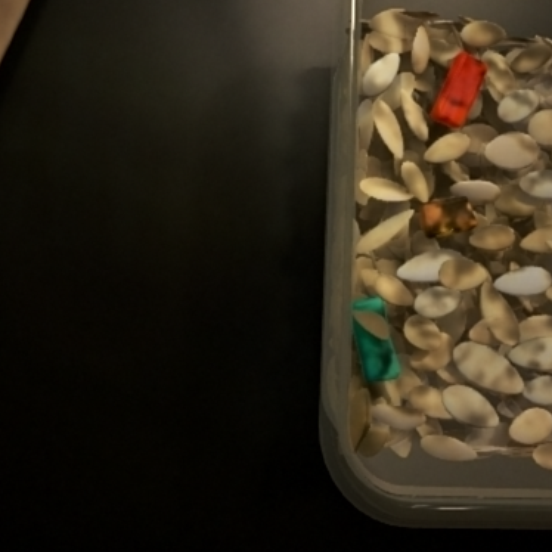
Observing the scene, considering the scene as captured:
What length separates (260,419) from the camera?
353 millimetres

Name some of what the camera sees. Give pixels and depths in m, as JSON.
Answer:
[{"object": "small orange block", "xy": [453, 216], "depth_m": 0.332}, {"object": "small green block", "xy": [381, 353], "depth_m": 0.322}]

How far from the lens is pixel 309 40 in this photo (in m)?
0.370

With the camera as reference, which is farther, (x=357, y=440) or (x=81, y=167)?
(x=81, y=167)

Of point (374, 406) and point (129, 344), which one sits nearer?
point (374, 406)

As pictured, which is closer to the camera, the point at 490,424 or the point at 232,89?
the point at 490,424

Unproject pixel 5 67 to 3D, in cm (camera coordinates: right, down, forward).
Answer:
(-9.2, -7.1, 34.1)

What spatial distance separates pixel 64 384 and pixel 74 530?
47 mm

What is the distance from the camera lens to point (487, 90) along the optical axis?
35.4 cm

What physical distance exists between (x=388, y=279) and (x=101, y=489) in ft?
0.384

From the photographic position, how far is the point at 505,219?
34.3cm

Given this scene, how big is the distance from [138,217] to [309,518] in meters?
0.119

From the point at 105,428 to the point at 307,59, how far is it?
0.150m

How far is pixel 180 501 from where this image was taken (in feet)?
1.128

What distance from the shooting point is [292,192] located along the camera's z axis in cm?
36.3

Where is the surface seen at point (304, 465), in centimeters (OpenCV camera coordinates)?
(1.0, 6.6, 35.6)

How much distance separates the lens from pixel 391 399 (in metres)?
0.326

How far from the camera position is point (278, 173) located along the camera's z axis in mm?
362
